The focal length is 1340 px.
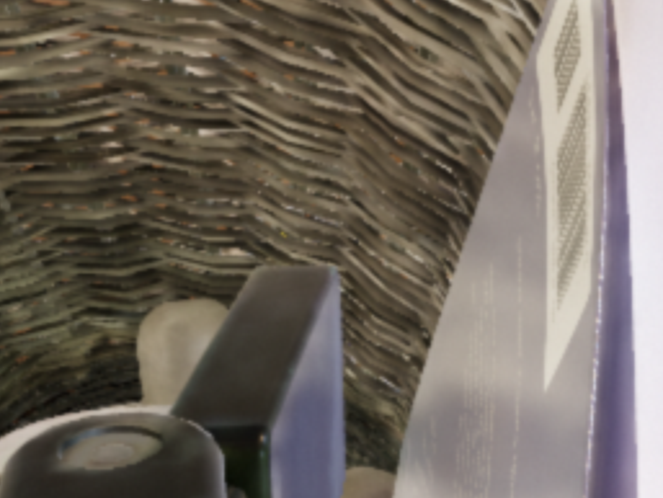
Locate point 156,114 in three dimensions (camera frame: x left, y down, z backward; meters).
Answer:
(0.040, -0.031, -0.315)

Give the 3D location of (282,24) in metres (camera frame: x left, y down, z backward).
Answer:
(0.010, -0.045, -0.273)

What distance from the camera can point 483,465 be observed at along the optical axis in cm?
22.3

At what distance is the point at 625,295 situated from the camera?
0.15 meters

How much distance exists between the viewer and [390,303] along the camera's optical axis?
34.0 centimetres

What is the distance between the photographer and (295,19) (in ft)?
0.88

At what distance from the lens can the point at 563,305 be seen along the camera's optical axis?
167 mm

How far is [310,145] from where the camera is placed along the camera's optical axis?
30.4cm

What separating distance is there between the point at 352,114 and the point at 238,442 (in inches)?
8.23

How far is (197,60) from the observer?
0.962 ft

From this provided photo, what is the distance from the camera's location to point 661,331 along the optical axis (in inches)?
5.54

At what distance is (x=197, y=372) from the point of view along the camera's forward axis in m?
0.09

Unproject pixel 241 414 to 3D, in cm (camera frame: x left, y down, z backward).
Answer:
(0.6, 1.1, -8.6)
